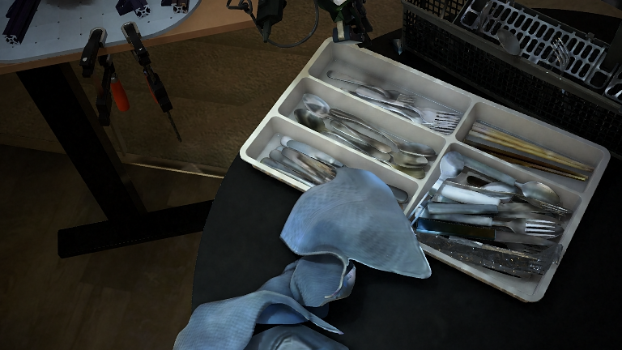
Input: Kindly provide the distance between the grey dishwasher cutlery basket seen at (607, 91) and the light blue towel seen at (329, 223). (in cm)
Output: 46.0 cm
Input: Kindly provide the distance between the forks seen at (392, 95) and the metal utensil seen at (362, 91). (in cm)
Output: 5.1 cm
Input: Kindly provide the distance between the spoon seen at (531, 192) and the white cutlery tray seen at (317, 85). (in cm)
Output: 38.6 cm
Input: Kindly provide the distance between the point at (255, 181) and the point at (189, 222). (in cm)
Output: 83.1 cm
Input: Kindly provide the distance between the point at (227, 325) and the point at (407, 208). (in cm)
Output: 31.0 cm
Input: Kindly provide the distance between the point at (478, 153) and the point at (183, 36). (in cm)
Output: 55.9 cm
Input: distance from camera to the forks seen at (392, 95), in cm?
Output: 124.7 cm
